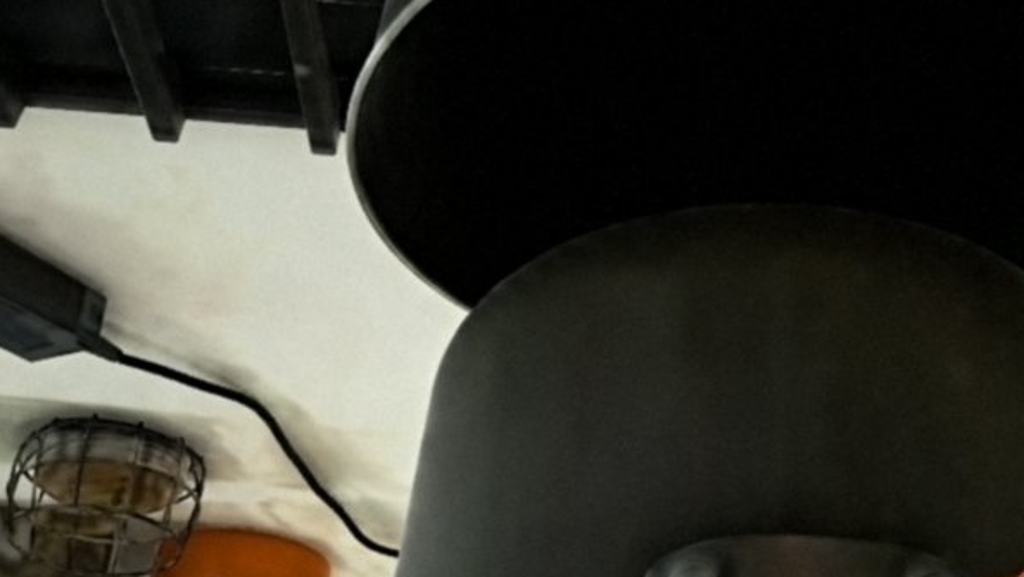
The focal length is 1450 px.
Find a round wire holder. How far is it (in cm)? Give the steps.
Position in the image: (38, 439)
Opposite edges: (8, 479), (200, 515)
Span in the image = √((200 − 8)² + (515 − 479)²) = 195 px
Actual span ≈ 12.0 cm
Distance = focal length × actual span / span in the image = 1450 × 12.0 / 195 = 89.2 cm
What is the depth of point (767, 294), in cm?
25.4
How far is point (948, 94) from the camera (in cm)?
42.4
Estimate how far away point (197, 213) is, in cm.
66.3
